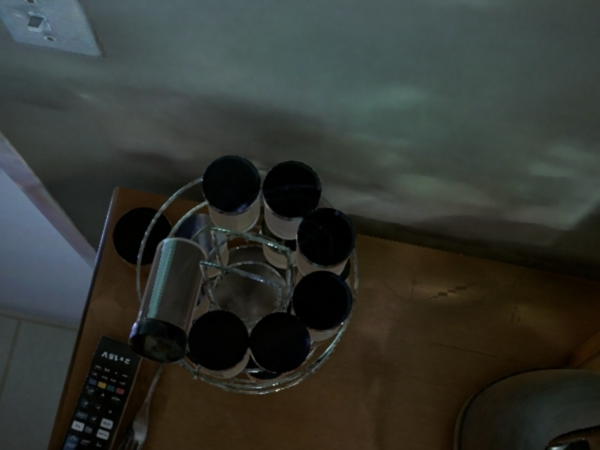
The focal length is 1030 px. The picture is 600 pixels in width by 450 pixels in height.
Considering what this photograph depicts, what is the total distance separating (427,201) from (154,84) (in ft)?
0.934

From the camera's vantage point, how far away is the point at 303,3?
611 millimetres

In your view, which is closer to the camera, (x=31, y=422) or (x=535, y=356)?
(x=535, y=356)

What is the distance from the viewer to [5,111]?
94.9 centimetres

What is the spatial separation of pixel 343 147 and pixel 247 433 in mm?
297

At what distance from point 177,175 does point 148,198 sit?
39 mm

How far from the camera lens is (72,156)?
41.37 inches

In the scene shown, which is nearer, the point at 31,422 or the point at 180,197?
the point at 180,197

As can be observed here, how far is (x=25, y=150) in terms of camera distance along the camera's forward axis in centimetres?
106.8

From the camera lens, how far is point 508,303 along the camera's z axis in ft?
3.283

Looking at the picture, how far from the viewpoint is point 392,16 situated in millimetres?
604

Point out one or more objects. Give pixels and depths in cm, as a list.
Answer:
- black remote control (89,415): 94.1 cm

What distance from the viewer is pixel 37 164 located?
1.114 metres

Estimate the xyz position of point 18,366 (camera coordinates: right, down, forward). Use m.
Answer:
(-0.507, 0.254, 1.850)

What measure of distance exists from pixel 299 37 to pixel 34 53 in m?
0.242

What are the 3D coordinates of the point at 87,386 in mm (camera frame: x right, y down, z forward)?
(-195, 149, 946)

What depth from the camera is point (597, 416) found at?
787 millimetres

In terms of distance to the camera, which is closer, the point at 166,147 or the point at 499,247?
the point at 166,147
